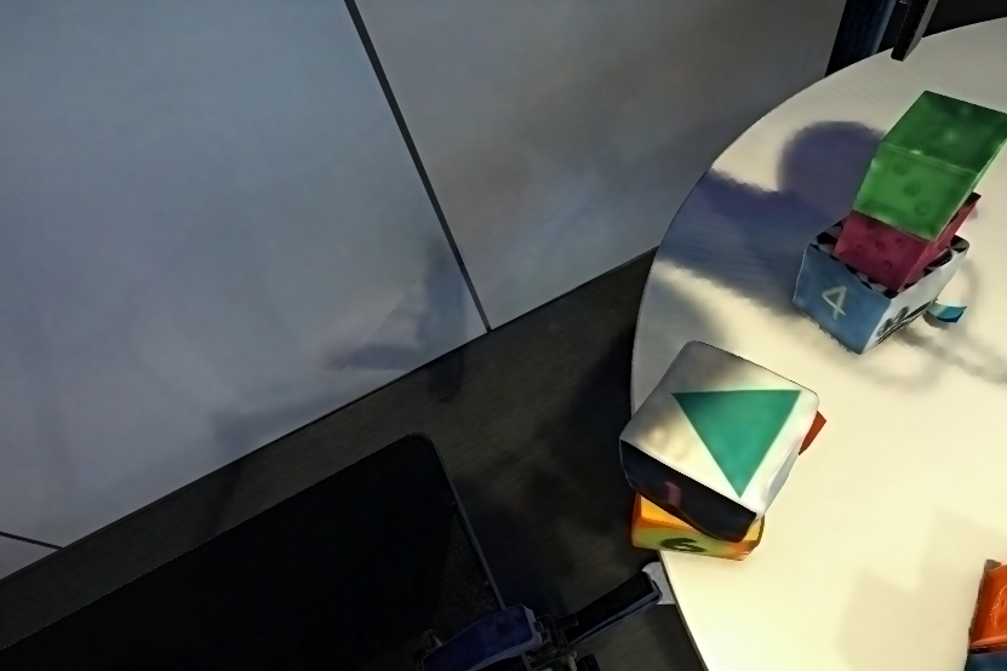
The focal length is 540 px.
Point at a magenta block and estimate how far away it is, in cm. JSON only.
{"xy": [897, 254], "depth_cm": 37.1}
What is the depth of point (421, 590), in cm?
37.5
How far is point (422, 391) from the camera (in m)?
1.42
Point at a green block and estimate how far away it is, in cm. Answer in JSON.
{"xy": [932, 167], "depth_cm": 31.2}
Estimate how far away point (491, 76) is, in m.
0.93
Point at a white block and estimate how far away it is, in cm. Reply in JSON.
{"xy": [720, 430], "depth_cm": 27.7}
